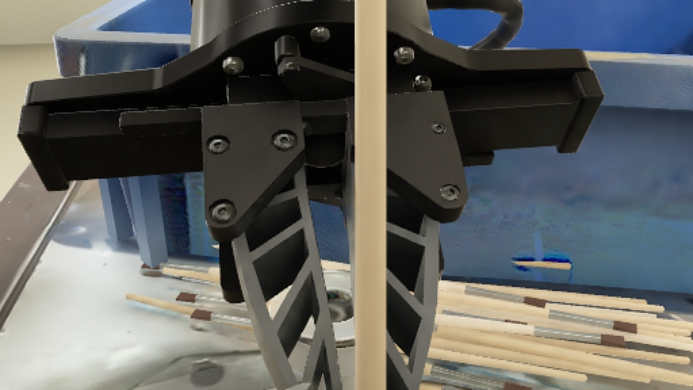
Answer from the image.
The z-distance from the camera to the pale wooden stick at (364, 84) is 3.4 inches.
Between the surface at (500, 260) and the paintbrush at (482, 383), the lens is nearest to the paintbrush at (482, 383).
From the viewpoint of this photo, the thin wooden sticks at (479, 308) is 13.4 inches away.
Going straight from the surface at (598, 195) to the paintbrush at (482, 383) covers 4.3 inches.
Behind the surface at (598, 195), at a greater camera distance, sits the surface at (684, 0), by 8.6 inches.
